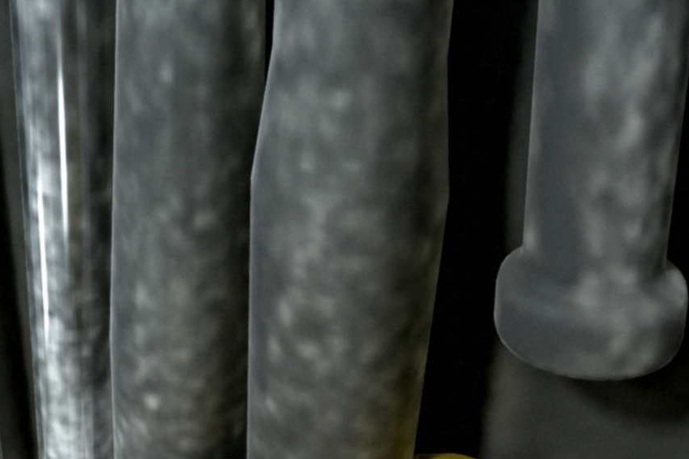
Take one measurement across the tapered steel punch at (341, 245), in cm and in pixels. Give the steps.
True size ≈ 1.7 cm
Edge pixels: (250, 241), (441, 250)
Size in pixels = √((441 − 250)² + (250 − 241)²) = 191 px
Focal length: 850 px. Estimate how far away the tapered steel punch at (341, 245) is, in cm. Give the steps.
Distance = focal length × true size / size in pixels = 850 × 1.7 / 191 = 7.6 cm
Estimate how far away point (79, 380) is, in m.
0.103
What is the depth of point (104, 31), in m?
0.081
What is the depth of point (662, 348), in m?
0.067
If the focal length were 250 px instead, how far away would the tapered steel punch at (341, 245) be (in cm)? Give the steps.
Distance = focal length × true size / size in pixels = 250 × 1.7 / 191 = 2.2 cm
